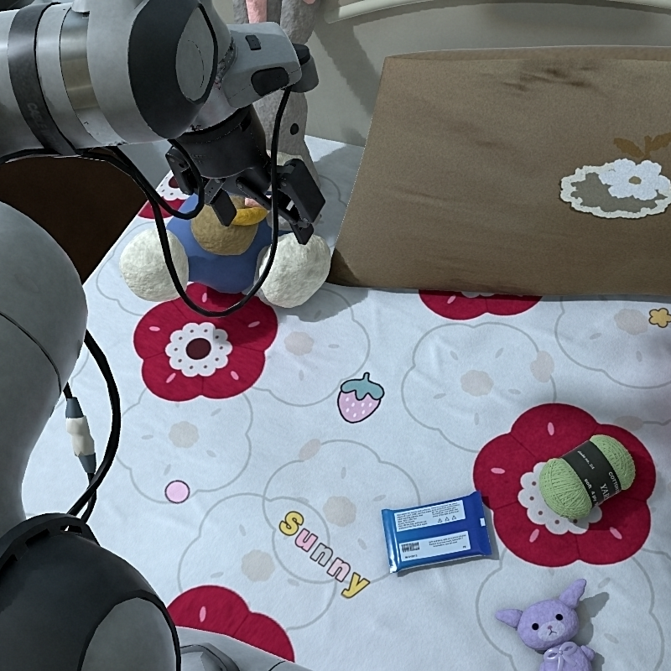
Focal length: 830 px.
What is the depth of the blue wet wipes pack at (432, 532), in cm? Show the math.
Real size ≈ 12.8 cm
Endpoints: (386, 541), (485, 522)
Size in pixels = √((485 - 386)² + (541 - 522)²) = 101 px
Depth = focal length · real size / size in pixels = 830 · 12.8 / 101 = 105.2 cm
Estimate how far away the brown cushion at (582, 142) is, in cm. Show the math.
Real size ≈ 33.9 cm
Endpoints: (579, 295), (584, 45)
Size in pixels = √((584 - 579)² + (295 - 45)²) = 250 px
Depth = focal length · real size / size in pixels = 830 · 33.9 / 250 = 112.5 cm
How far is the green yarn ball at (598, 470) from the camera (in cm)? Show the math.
Real size ≈ 11.8 cm
Endpoints: (544, 500), (629, 454)
Size in pixels = √((629 - 544)² + (500 - 454)²) = 97 px
Depth = focal length · real size / size in pixels = 830 · 11.8 / 97 = 101.0 cm
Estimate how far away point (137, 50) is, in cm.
52.3
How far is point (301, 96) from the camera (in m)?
1.198
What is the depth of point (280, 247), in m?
1.184
